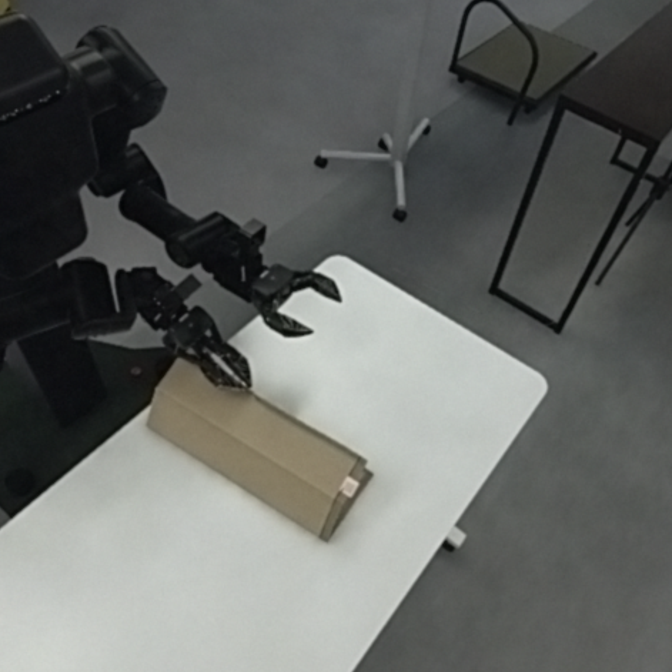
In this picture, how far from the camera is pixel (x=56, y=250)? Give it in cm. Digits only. 117.4
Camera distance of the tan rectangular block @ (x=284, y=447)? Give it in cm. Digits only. 113.8
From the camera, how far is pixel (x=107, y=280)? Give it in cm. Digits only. 110.0
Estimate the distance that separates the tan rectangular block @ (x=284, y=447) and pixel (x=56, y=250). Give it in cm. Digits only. 54.2
